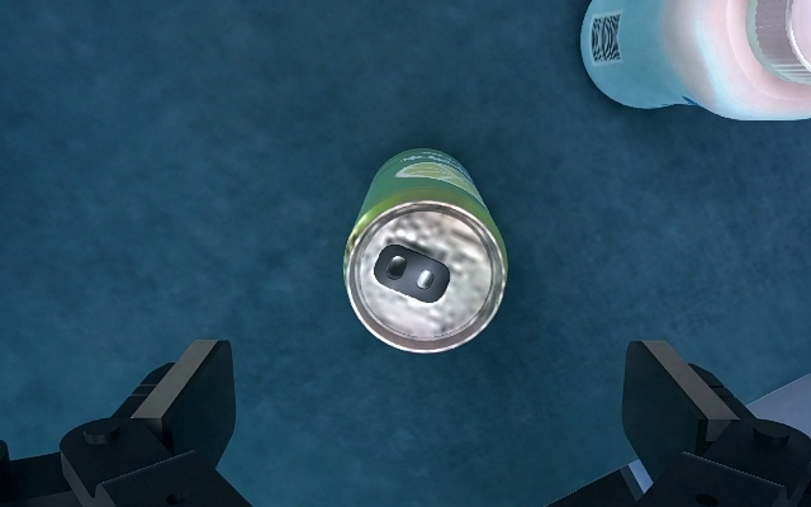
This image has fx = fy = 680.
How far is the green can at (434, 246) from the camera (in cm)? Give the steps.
True size ≈ 5.3 cm
Edge pixels: (347, 290), (491, 218)
Apparent size = √((491 - 347)² + (290 - 218)²) = 161 px
Distance from the camera = focal length × true size / apparent size = 680 × 5.3 / 161 = 22.4 cm
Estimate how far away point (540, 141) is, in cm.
35.4
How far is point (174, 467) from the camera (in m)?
0.086
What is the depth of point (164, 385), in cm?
12.2
